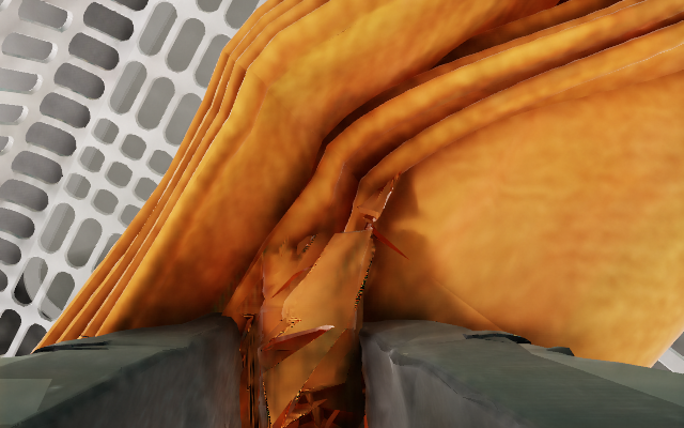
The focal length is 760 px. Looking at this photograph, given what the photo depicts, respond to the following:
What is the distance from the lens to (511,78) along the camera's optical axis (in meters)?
0.08

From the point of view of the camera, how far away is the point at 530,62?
3.14 inches

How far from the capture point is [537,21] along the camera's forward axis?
0.08 meters

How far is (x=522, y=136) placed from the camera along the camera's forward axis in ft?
0.27

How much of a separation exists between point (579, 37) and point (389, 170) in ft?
0.08

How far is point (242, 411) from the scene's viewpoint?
8.3cm

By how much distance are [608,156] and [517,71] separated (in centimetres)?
1.4

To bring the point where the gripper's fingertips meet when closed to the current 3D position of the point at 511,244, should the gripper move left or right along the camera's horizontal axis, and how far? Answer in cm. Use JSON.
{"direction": "right", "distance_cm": 2.2}

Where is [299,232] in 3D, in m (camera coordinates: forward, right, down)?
(0.079, -0.004, 0.002)

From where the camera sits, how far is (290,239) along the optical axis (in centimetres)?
7.9

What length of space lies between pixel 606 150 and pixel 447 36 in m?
0.02

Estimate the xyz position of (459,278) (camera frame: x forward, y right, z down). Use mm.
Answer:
(80, 12, 7)

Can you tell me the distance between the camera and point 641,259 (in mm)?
79

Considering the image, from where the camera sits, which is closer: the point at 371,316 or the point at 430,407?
the point at 430,407

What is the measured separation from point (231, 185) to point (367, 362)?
2.2cm

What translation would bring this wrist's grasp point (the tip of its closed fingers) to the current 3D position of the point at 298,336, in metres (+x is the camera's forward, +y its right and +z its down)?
(-0.017, -0.001, -0.006)

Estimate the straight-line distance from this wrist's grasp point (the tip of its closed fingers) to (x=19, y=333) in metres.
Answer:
0.31

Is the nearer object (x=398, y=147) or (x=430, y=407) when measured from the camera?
(x=430, y=407)

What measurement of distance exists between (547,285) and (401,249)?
0.61 inches

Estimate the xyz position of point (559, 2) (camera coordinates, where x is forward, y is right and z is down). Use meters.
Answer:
(0.092, 0.027, -0.026)

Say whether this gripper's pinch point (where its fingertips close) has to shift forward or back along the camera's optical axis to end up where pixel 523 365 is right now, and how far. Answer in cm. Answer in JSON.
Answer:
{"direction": "back", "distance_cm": 3.9}

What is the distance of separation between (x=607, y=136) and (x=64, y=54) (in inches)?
11.42

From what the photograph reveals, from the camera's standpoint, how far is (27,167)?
35.7 centimetres

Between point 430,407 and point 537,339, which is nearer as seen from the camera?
point 430,407

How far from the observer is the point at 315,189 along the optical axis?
0.08m
